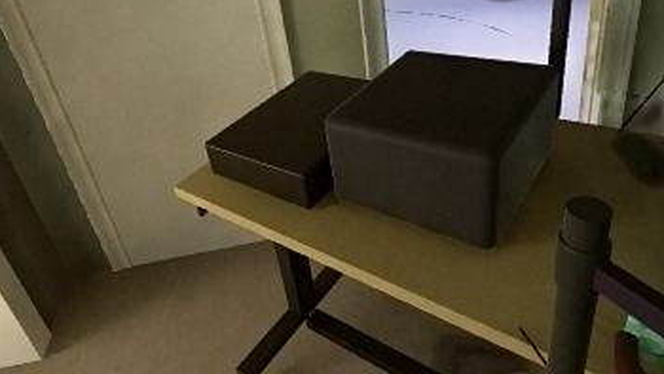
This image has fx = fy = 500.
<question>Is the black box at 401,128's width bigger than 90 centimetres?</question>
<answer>no</answer>
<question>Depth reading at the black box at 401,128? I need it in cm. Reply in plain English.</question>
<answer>About 84.6 centimetres from the camera.</answer>
